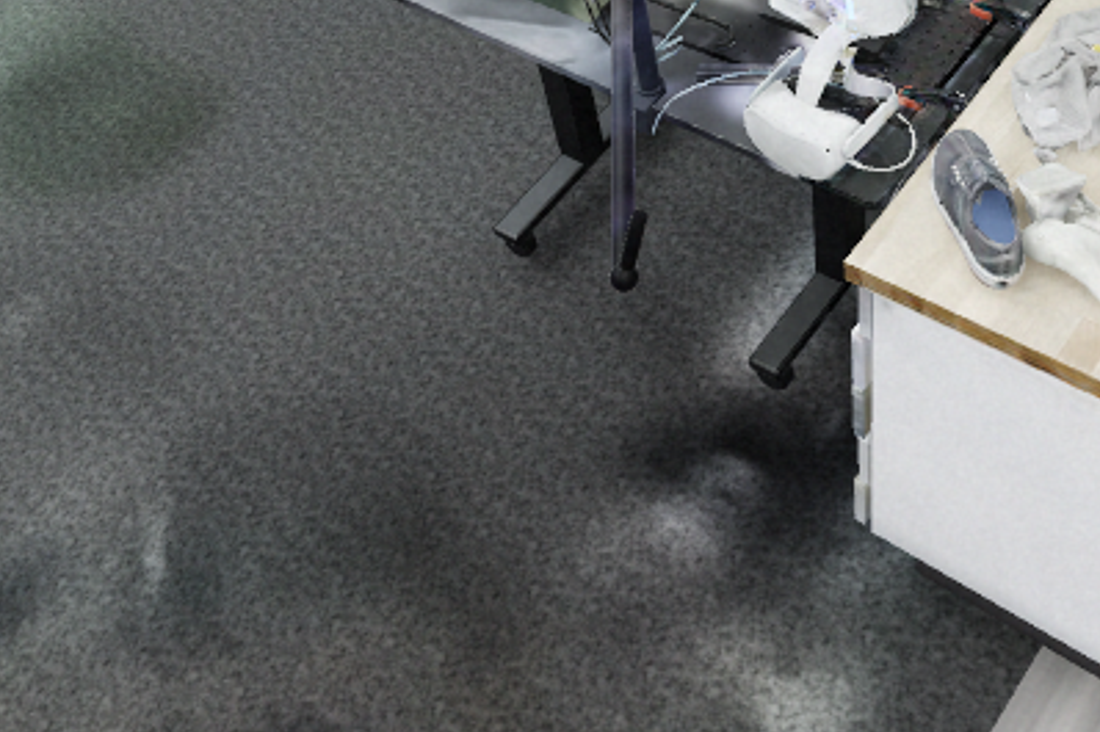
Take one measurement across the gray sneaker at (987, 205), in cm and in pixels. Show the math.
Physical size ≈ 9.3 cm
Edge pixels: (947, 226), (1011, 194)
Apparent size = √((1011 − 947)² + (226 − 194)²) = 72 px
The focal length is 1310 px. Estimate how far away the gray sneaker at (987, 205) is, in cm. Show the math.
Depth = focal length × physical size / apparent size = 1310 × 9.3 / 72 = 169.2 cm
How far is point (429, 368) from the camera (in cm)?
274.8
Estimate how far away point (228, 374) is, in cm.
284.0
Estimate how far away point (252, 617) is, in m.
2.477
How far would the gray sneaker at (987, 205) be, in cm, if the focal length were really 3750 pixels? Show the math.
Depth = focal length × physical size / apparent size = 3750 × 9.3 / 72 = 484.4 cm
